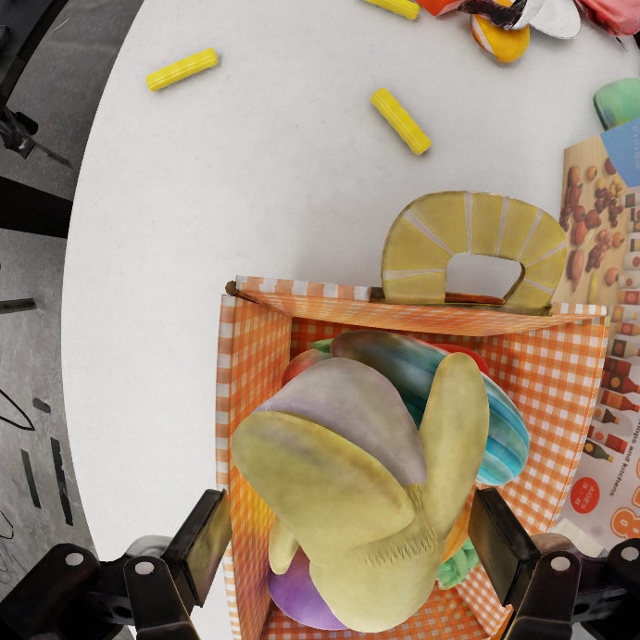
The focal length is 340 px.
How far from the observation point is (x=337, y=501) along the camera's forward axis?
3.26 inches

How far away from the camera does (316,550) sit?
8.9 centimetres

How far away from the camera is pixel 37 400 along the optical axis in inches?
41.30

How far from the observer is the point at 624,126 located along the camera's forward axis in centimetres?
14.6

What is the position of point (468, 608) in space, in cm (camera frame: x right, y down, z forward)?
(10.9, 24.2, 19.3)

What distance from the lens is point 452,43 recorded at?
0.644ft

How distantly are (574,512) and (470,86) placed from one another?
1.047 ft

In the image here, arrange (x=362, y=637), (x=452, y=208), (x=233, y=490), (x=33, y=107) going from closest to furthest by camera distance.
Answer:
(x=452, y=208), (x=233, y=490), (x=362, y=637), (x=33, y=107)

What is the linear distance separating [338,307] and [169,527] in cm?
24.0

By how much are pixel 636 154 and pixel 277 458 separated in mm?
269

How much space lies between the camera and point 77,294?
200 millimetres

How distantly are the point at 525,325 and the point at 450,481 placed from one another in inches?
4.38

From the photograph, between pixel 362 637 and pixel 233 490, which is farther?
pixel 362 637

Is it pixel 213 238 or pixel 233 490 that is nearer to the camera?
pixel 233 490

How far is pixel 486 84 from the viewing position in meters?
0.204

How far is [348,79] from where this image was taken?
196mm

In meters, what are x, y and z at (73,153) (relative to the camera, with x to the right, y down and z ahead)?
(-0.937, -0.561, 0.936)

